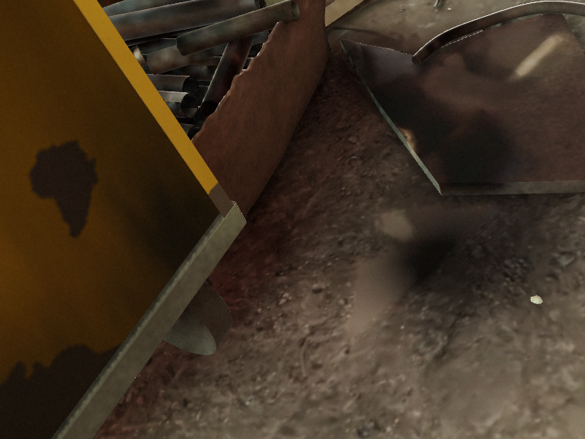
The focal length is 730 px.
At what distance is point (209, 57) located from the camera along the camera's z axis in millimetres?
718

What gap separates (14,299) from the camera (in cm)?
36.2

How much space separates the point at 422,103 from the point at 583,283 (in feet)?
0.836

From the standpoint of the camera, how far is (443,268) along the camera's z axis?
1.864 ft

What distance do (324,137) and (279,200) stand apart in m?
0.094

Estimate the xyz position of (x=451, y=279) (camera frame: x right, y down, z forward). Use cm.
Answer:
(12.1, 4.6, 55.9)

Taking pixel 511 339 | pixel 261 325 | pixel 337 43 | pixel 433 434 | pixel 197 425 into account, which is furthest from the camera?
pixel 337 43

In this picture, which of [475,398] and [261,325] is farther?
[261,325]

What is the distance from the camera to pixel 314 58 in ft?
2.533

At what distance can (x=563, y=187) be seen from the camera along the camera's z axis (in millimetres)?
578

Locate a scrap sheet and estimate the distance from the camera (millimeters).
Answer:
(535, 117), 636 millimeters

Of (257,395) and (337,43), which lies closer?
(257,395)

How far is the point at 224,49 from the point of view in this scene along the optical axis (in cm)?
70.9

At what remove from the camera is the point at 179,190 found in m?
0.445

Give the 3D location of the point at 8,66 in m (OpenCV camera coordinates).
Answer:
(-0.134, -0.072, 0.341)

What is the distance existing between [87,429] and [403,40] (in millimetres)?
575

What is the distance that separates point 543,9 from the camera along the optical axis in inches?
28.88

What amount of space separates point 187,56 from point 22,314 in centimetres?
40.7

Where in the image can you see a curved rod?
(519, 12)
